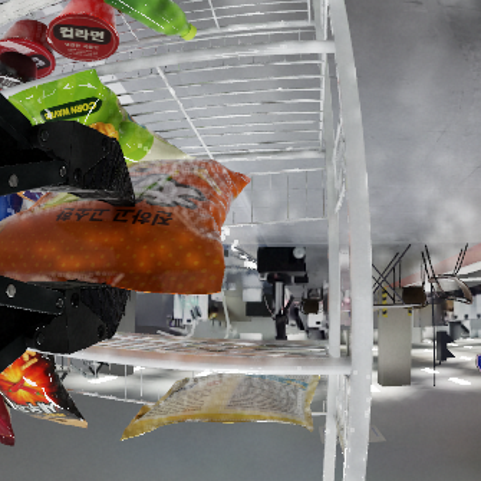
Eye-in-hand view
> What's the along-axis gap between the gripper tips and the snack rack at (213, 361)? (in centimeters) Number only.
6.6
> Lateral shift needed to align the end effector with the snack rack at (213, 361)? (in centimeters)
right: 3.2
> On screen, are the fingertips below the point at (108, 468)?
no
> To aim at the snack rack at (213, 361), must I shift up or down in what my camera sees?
down
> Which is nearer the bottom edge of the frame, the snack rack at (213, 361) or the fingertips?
the snack rack at (213, 361)
